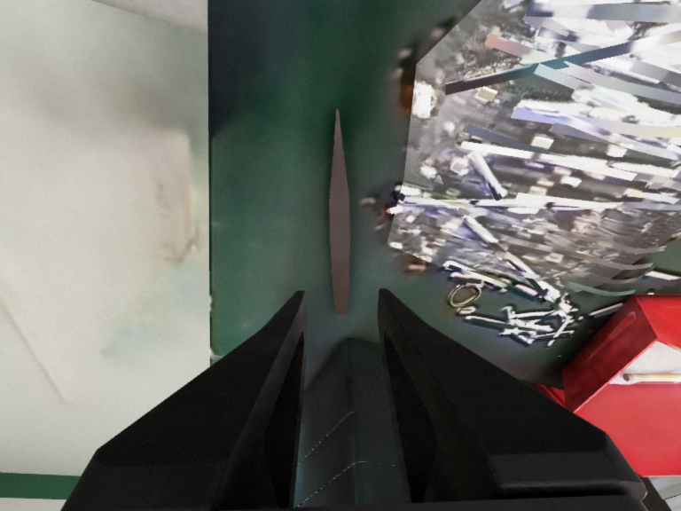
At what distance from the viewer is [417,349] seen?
68 millimetres

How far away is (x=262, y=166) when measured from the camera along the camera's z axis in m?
0.136

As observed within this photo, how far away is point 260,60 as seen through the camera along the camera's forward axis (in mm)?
111

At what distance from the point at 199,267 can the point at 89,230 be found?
1.159 ft

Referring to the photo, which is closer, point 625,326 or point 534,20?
point 534,20

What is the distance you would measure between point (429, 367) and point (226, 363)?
0.040 metres

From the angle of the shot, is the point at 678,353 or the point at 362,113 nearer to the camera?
the point at 362,113

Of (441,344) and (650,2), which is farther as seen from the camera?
(650,2)

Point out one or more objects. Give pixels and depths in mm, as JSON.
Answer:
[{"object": "slender tapered strip", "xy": [337, 230], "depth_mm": 152}, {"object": "white strip", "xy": [556, 161], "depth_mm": 135}]

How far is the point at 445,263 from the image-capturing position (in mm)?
173

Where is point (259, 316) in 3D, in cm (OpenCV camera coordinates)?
(-5.1, 3.8, 19.8)

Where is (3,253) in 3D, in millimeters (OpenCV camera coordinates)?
(-1147, -8, 1080)

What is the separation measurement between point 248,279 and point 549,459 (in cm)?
15.9

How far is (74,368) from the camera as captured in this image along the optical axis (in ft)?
5.035

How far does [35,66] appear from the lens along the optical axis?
0.738 metres

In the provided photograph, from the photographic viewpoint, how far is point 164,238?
106.0 cm

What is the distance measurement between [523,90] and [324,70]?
2.91 inches

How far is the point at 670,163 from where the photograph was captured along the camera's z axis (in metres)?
0.139
